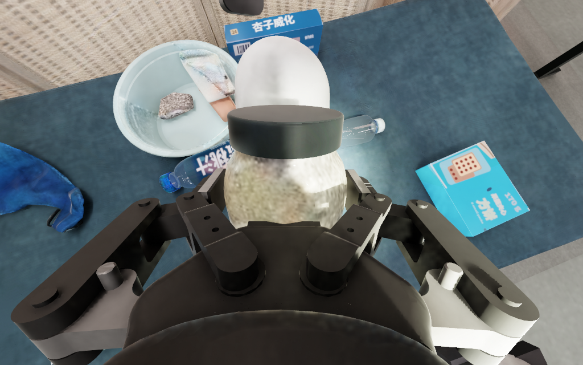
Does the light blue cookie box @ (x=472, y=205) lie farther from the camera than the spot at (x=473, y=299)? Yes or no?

Yes.

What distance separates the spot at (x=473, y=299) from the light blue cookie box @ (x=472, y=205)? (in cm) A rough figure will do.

47

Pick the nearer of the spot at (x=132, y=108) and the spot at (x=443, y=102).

spot at (x=132, y=108)

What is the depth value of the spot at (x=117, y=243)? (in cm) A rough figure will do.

7

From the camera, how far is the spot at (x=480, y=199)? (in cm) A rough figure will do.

42

